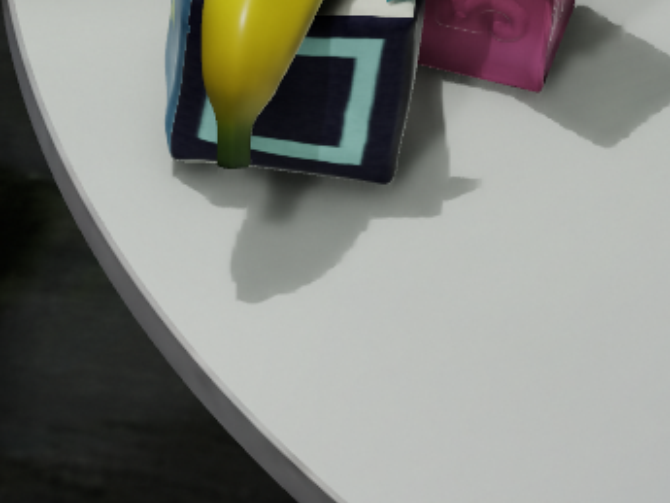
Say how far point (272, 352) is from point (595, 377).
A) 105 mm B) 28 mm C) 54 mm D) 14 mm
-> A
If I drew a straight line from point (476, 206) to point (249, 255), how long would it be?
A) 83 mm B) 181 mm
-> A
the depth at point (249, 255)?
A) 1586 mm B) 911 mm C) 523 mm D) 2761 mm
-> B
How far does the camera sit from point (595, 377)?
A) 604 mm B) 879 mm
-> B
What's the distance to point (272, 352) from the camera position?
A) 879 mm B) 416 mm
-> A
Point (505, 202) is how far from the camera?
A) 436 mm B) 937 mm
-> B
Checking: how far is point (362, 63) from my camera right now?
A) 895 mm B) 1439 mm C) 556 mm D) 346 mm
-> A
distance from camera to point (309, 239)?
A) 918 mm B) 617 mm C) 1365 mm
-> A
